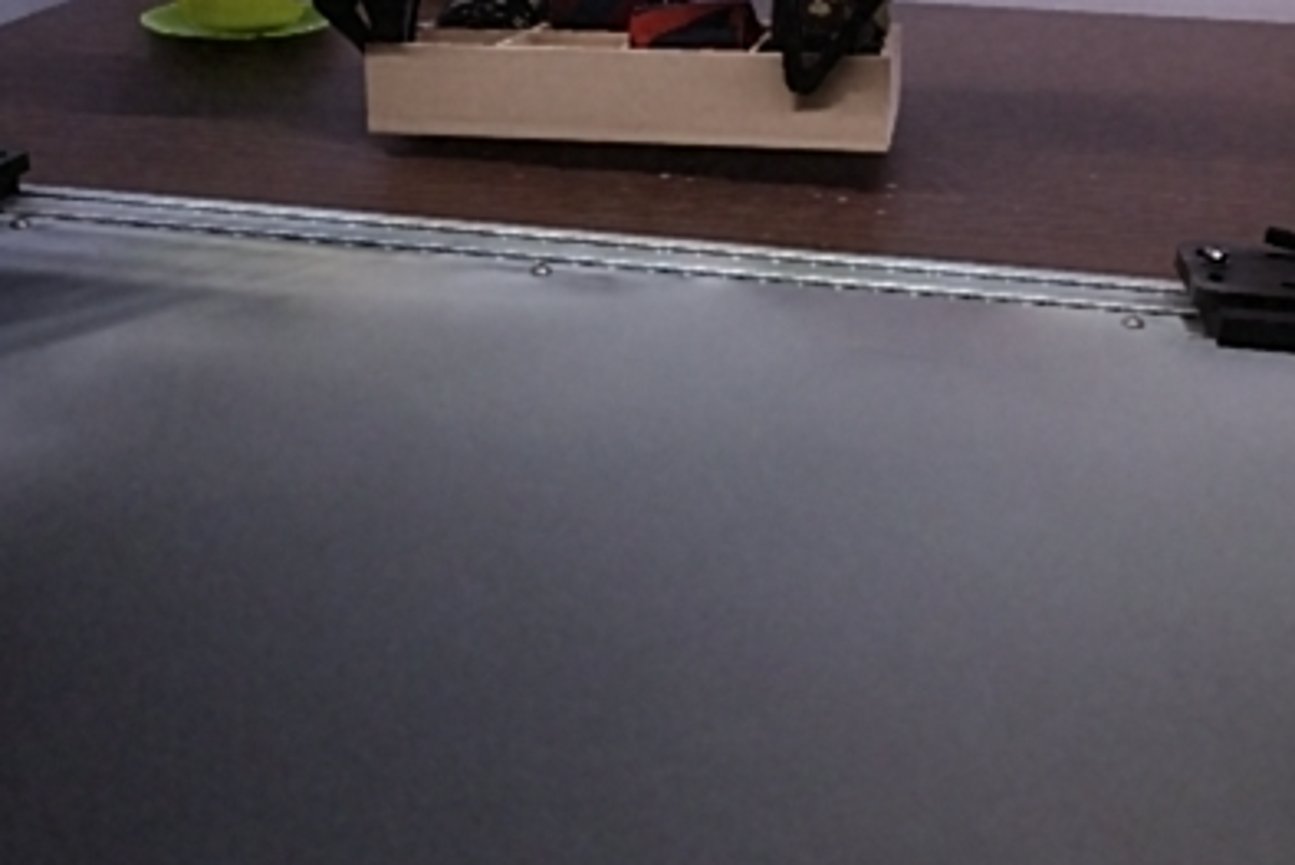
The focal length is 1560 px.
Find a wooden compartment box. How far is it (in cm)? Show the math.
Position in the image: (724, 110)
Edge pixels: (365, 77), (899, 87)
Apparent size = √((899 - 365)² + (87 - 77)²) = 534 px
Actual size ≈ 31.4 cm
Distance = focal length × actual size / apparent size = 1560 × 31.4 / 534 = 91.7 cm
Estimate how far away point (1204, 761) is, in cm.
41.7
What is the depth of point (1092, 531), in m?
0.530
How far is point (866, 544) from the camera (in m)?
0.518
